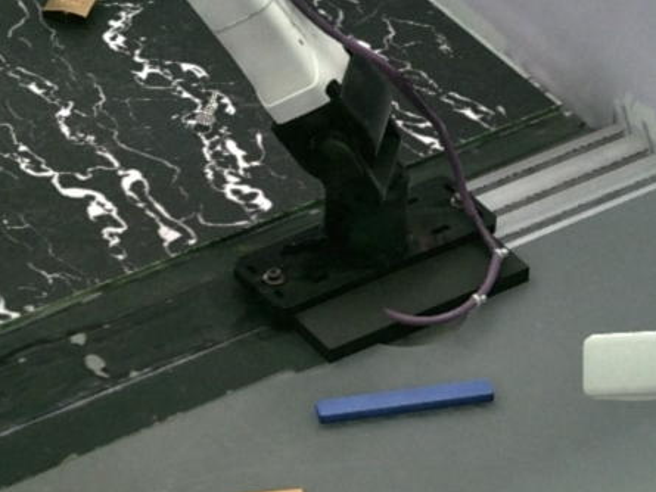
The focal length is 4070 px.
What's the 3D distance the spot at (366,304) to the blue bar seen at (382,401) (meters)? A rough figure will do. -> I get 0.1 m.
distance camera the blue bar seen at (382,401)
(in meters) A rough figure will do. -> The camera is 2.9 m from the blue bar seen at (382,401).
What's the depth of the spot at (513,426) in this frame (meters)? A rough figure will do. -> About 2.9 m from the camera.
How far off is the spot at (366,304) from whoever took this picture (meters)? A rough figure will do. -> The spot at (366,304) sits about 3.0 m away.
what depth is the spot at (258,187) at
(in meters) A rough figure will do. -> Looks like 3.1 m.
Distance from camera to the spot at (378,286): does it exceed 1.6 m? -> yes
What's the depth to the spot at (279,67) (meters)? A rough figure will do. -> The camera is 2.9 m from the spot at (279,67).
